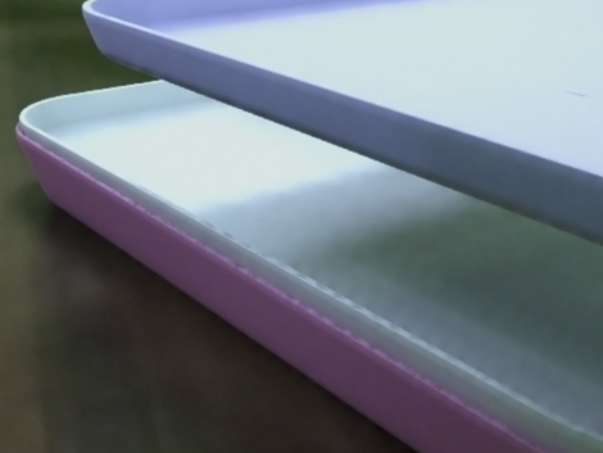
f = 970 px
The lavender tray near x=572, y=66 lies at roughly two hundred fifty-two millimetres from the camera.
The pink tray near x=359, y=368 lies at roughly two hundred forty-six millimetres from the camera.
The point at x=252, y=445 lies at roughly two hundred fifty-three millimetres from the camera.
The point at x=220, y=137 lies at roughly four hundred fourteen millimetres from the camera.
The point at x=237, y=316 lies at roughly two hundred ninety-four millimetres from the camera.
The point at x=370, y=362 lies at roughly two hundred thirty-nine millimetres from the camera.
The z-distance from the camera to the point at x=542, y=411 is one hundred ninety-nine millimetres.
